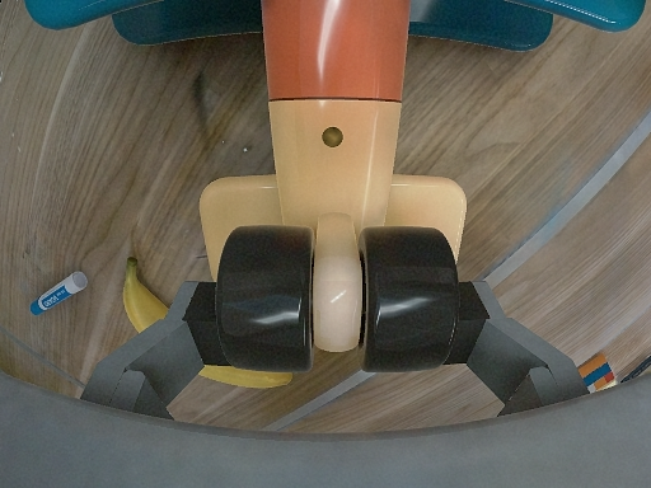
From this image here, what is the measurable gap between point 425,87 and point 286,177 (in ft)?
0.388

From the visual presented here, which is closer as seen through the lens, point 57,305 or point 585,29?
point 585,29

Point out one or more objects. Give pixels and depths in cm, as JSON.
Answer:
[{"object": "marker", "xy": [61, 290], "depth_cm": 25.0}]

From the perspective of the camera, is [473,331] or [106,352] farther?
[106,352]

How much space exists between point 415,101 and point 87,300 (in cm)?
34.7

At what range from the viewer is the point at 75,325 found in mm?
305

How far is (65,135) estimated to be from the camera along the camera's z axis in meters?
0.187

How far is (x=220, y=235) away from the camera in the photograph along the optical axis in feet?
0.443

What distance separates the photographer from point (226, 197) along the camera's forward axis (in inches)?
4.99

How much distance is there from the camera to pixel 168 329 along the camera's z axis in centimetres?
7.0

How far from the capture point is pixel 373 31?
8.6 centimetres

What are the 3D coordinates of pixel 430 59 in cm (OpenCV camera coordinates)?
(6.1, -10.7, 16.6)

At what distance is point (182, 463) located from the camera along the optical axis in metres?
0.036

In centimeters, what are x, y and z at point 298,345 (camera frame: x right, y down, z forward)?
(-0.6, 2.3, 7.2)

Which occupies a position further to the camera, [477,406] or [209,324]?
[477,406]

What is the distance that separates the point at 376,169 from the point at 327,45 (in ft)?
0.145

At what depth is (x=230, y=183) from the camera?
12.5 centimetres

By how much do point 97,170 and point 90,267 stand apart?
0.338 feet
